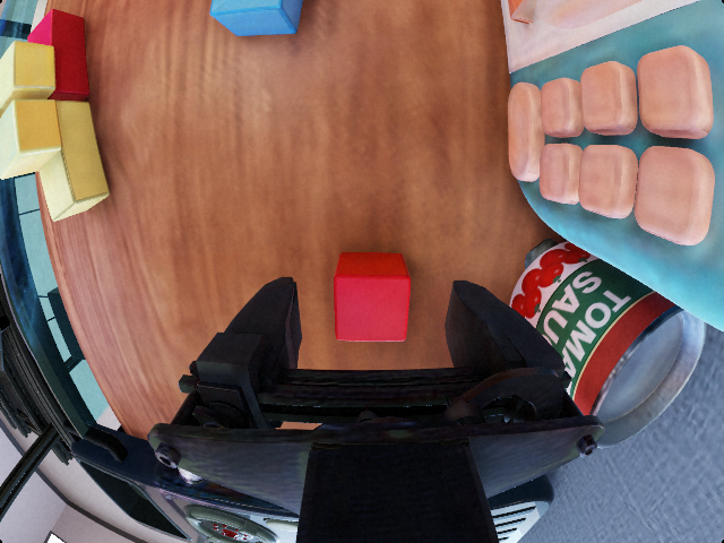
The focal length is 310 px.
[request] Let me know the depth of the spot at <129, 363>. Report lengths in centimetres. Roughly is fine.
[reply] Depth: 17 centimetres.
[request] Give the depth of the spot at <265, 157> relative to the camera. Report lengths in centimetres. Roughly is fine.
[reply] Somewhere near 13 centimetres.
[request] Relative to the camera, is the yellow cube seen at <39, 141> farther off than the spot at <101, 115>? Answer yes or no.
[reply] No.
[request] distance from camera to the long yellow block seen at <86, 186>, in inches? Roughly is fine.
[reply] Looks like 4 inches.
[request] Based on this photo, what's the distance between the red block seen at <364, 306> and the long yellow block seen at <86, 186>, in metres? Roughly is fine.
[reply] Looks like 0.16 metres.
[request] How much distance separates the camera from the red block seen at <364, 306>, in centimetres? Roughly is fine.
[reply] It's 12 centimetres away.
